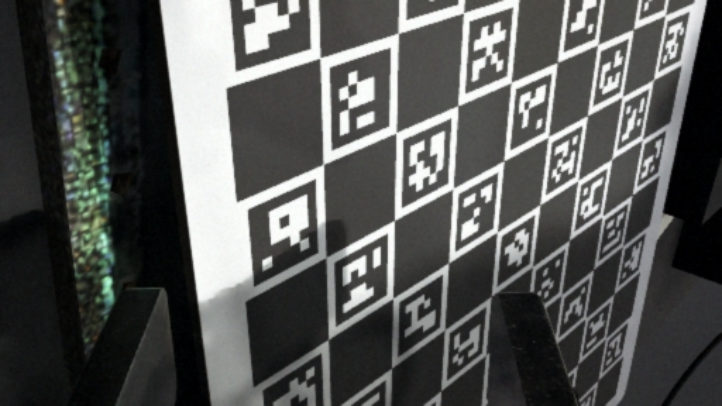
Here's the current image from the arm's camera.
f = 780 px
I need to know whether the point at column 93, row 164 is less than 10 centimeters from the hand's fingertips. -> yes
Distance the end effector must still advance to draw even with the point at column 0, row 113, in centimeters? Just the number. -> 3.4
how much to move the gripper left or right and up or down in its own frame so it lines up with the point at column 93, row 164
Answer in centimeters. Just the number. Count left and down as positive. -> 4.7, -1.2
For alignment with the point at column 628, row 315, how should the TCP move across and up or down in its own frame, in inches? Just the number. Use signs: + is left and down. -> -4.2, 4.0
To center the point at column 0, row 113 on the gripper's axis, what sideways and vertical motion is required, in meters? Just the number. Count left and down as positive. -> 0.061, -0.024
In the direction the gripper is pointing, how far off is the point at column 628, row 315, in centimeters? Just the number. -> 14.1
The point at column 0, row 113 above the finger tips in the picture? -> yes
